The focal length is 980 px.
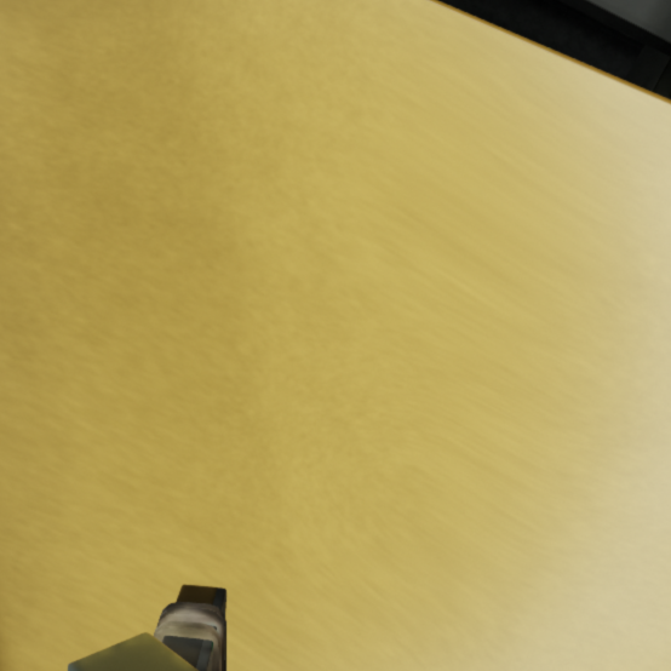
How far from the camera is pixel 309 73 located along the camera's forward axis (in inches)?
17.19

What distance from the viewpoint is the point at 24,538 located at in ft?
1.519

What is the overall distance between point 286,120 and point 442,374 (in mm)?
134

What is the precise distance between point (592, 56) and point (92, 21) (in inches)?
43.49

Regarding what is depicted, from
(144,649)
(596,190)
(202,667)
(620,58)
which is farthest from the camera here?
(620,58)

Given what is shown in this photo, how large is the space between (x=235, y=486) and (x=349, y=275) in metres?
0.111

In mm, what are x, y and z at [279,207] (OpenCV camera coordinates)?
(-25, -58, 443)

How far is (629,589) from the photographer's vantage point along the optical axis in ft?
1.477

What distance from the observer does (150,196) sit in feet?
1.461

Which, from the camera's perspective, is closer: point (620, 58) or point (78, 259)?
point (78, 259)

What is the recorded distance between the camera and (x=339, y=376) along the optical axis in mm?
448

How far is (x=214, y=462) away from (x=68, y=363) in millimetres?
82

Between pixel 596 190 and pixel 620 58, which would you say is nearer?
pixel 596 190

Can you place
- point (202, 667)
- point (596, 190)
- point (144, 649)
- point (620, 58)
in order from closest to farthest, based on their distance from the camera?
point (144, 649)
point (202, 667)
point (596, 190)
point (620, 58)

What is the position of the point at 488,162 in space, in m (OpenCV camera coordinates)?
(0.068, -0.076, 0.436)

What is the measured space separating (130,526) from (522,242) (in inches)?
8.77

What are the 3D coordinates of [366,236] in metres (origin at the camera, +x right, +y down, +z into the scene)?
(0.014, -0.044, 0.442)

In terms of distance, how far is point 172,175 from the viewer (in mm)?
444

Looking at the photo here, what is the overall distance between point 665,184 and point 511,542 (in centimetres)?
17.3

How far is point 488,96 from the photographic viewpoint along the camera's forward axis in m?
0.433

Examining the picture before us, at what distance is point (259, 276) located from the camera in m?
0.446

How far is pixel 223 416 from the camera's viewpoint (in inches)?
17.82
